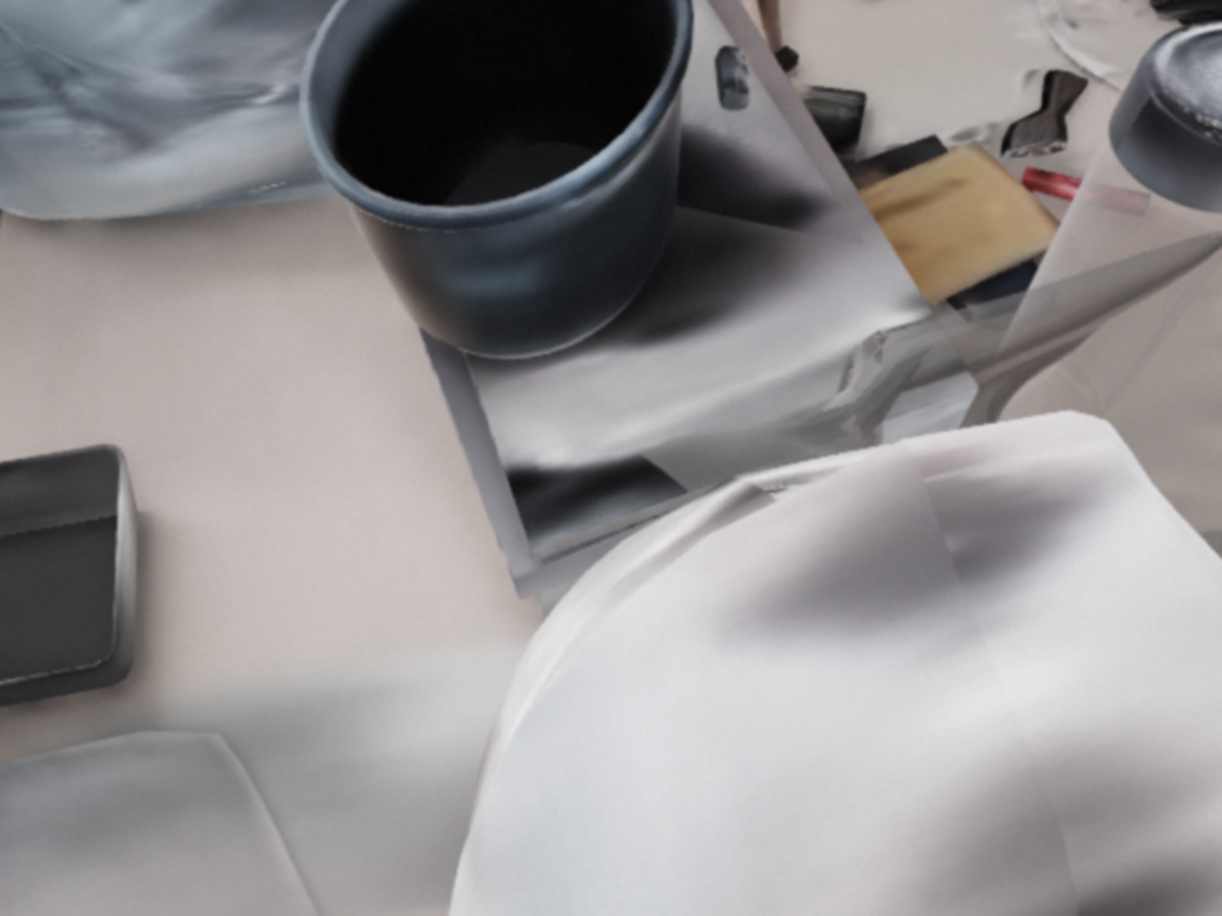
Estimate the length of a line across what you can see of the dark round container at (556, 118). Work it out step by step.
Real size ≈ 13.4 cm
Edge pixels: (304, 137), (681, 137)
Size in pixels = 681 - 304 = 377 px
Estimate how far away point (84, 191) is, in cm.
60.3
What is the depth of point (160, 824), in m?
0.47
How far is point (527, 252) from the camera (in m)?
0.36
